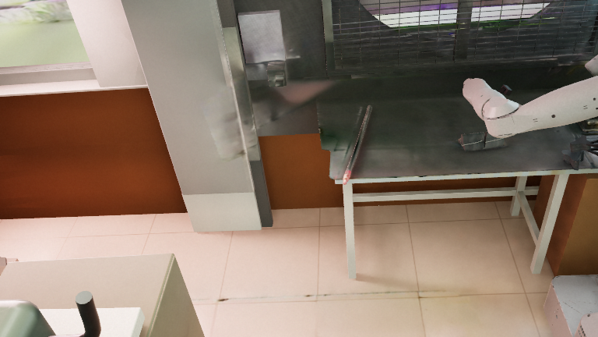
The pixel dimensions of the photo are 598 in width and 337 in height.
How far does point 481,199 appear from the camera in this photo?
3.092 metres

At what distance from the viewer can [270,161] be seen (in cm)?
299.1

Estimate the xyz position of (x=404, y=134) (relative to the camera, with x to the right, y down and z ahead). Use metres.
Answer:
(0.480, -0.154, 2.428)

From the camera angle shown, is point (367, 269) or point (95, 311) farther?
point (367, 269)

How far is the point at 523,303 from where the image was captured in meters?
2.558

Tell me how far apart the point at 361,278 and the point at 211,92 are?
1212mm

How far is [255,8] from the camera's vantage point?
242.2 cm

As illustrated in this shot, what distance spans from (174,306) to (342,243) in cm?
140.0

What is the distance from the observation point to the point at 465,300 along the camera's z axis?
2.604m

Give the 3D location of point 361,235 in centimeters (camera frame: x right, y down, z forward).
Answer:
(35.2, 37.8, 299.5)

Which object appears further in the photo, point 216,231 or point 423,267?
point 216,231

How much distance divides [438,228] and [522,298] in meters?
0.580

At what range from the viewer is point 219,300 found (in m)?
2.749

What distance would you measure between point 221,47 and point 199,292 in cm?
127.2

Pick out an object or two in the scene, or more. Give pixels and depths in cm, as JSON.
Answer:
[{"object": "long thin rod", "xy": [364, 123], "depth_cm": 247.8}]

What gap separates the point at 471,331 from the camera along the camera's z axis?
2.471 meters

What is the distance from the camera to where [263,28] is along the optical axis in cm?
244.5

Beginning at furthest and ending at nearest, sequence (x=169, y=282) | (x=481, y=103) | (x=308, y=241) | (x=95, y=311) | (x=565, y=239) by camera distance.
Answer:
(x=308, y=241)
(x=565, y=239)
(x=481, y=103)
(x=169, y=282)
(x=95, y=311)
